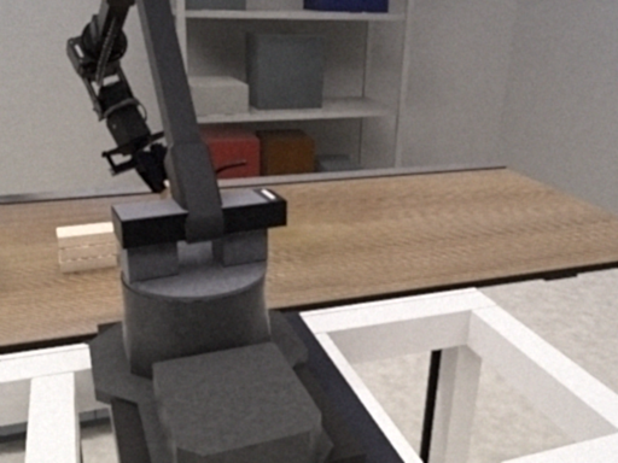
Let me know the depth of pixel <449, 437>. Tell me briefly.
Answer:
Pixel <449, 437> appears at a camera distance of 676 millimeters.
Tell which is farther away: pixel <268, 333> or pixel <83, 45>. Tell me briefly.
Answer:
Between pixel <268, 333> and pixel <83, 45>, the object deeper in the scene is pixel <83, 45>.
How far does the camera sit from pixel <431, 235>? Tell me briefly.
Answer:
The camera sees pixel <431, 235> at a depth of 820 millimeters.
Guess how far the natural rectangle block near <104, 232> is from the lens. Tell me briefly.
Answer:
From the viewpoint of this photo, the natural rectangle block near <104, 232> is 683 millimeters away.
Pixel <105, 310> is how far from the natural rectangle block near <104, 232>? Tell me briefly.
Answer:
The Euclidean distance from the natural rectangle block near <104, 232> to pixel <105, 310> measures 109 millimeters.
